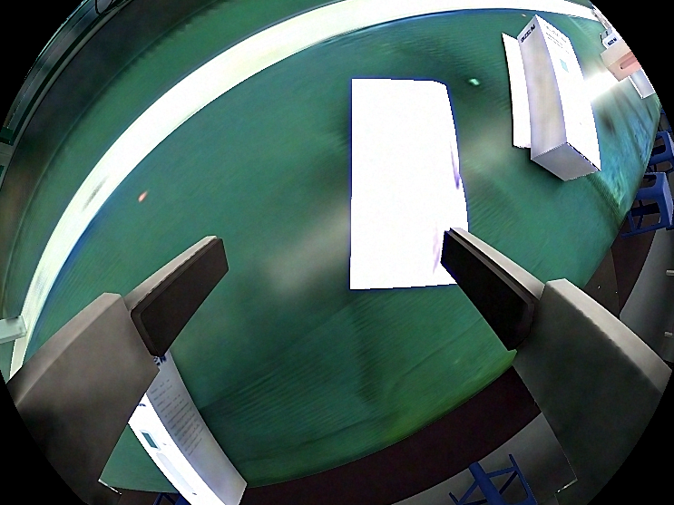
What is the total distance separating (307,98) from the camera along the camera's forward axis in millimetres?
155

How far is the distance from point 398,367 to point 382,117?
0.579 ft

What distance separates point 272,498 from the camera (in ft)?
2.98

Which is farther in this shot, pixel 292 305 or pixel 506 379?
pixel 506 379

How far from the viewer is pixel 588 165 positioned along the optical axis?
4.34 inches

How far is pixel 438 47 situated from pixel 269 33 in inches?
6.06

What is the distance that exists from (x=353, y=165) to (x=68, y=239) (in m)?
0.32

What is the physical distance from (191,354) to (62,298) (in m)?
0.22

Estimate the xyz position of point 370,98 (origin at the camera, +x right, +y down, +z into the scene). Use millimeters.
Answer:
(24, -111, 152)

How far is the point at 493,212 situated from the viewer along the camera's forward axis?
155 millimetres

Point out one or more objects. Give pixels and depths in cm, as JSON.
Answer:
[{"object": "long white carton", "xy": [565, 147], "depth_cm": 11.1}]

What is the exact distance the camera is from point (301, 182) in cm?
15.6

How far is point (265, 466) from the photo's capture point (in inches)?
6.24

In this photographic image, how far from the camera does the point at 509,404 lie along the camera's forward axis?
0.90 metres

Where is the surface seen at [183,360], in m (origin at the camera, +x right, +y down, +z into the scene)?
(-0.123, 0.087, 0.158)

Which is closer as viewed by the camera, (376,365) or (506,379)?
(376,365)

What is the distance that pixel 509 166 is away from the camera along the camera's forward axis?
155 millimetres
